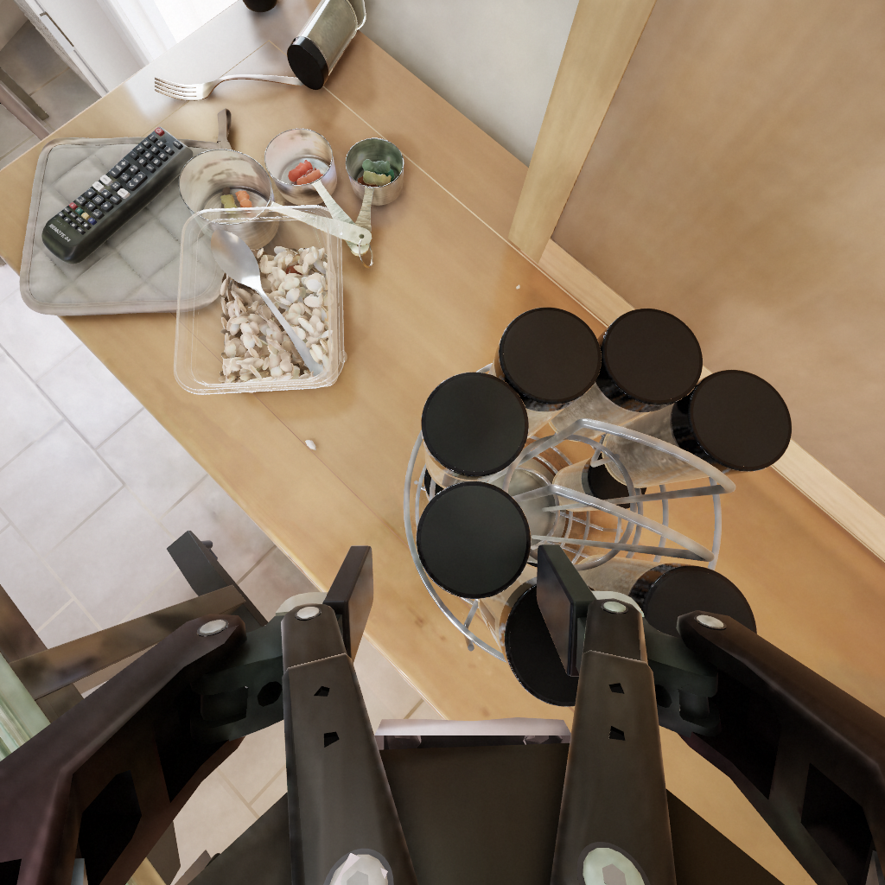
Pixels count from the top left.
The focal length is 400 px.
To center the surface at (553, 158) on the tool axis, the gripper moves 0.089 m right and 0.249 m up.
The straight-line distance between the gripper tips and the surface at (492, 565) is 0.018 m.
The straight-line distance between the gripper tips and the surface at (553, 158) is 0.355 m.
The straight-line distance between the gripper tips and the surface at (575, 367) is 0.097 m.
